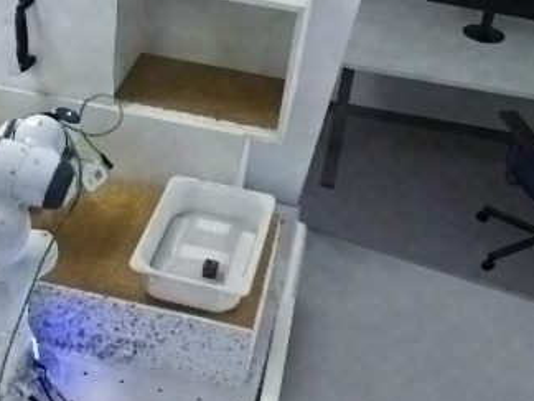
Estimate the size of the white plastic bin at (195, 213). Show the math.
Physical span ≈ 29.2 cm
Opposite edges: (146, 227), (258, 259)
Apparent span = √((258 - 146)² + (259 - 227)²) = 116 px
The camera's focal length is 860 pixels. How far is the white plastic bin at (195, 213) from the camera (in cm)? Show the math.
Depth = focal length · physical span / apparent span = 860 · 29.2 / 116 = 216.5 cm
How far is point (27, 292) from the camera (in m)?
1.988
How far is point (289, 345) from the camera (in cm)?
226.4
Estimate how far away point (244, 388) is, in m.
2.128
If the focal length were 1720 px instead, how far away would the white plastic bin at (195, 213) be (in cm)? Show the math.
Depth = focal length · physical span / apparent span = 1720 · 29.2 / 116 = 433.0 cm
